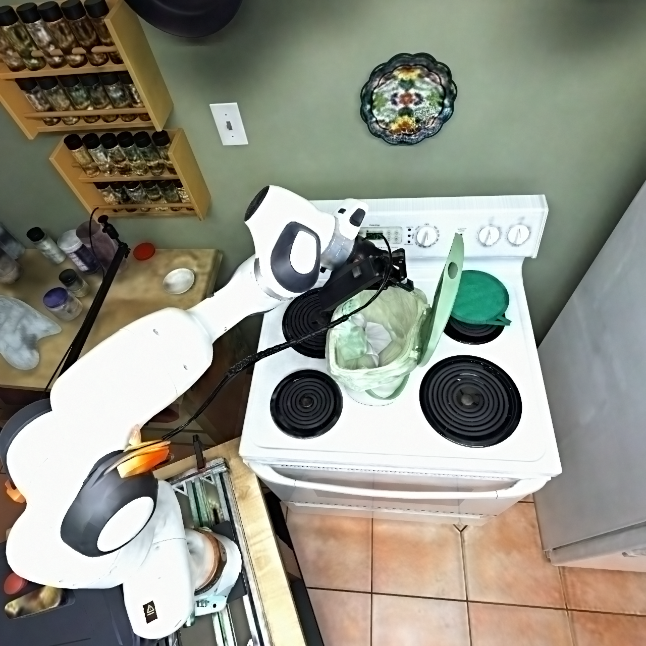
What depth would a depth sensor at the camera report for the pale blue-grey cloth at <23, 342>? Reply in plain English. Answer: 1.320 m.
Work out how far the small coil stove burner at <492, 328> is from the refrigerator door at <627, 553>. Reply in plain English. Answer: Estimated: 0.663 m.
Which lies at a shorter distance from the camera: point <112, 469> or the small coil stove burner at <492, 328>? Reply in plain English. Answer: Closer: point <112, 469>
